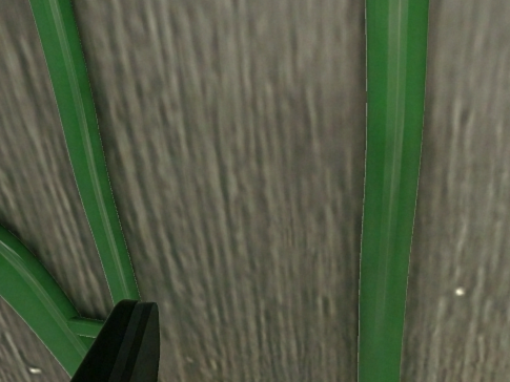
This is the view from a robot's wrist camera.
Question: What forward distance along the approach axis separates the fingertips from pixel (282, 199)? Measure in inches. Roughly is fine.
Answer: 2 inches

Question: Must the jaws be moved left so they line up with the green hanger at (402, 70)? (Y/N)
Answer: N

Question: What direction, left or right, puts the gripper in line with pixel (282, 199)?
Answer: left

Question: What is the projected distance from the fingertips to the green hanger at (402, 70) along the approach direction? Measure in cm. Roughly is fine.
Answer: 4 centimetres

